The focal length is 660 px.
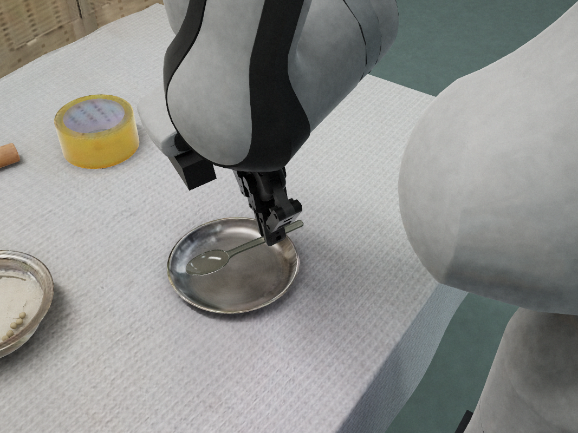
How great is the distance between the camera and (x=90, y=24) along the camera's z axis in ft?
4.568

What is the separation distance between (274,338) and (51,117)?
1.612ft

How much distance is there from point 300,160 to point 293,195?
0.069m

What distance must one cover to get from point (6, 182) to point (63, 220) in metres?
0.111

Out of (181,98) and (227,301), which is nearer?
(181,98)

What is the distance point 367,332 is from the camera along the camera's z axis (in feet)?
2.139

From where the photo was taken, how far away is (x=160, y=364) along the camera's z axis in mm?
625

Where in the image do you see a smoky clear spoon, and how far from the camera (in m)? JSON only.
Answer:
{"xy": [195, 268], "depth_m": 0.679}

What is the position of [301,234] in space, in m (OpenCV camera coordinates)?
(0.014, 0.021, 0.753)

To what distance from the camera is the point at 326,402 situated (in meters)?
0.595

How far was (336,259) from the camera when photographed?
724 mm

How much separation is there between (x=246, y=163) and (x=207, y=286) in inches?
12.45

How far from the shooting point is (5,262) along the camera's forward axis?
2.216 feet

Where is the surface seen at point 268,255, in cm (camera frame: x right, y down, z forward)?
(-2.2, 4.3, 72.7)

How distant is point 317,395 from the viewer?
600 millimetres

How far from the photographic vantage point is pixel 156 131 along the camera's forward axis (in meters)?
0.527

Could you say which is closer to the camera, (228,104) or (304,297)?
(228,104)

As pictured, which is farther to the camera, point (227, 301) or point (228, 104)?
point (227, 301)
